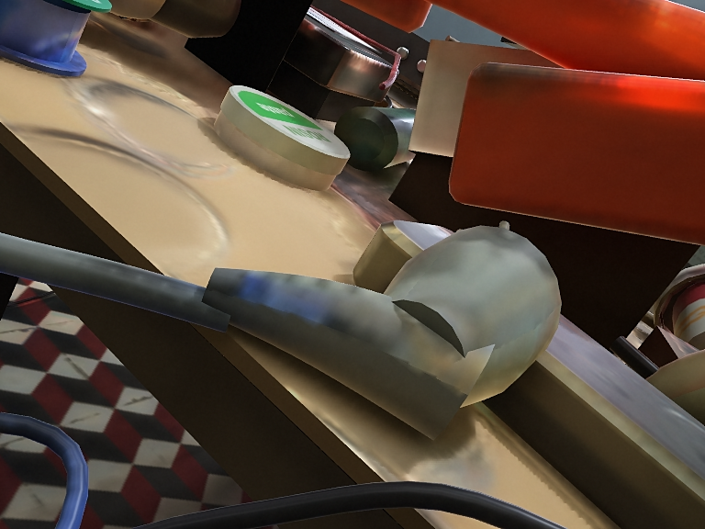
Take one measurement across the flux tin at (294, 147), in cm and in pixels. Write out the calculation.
Actual size ≈ 5.8 cm
Endpoints: (220, 105), (339, 173)
Apparent size = √((339 − 220)² + (173 − 105)²) = 137 px
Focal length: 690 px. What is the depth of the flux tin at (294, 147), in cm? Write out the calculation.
Depth = focal length × actual size / apparent size = 690 × 5.8 / 137 = 29.2 cm
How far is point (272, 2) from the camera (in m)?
0.386
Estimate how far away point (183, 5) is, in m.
0.323
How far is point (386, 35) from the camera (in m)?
0.569
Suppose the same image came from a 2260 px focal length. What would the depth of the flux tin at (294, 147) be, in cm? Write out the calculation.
Depth = focal length × actual size / apparent size = 2260 × 5.8 / 137 = 95.7 cm
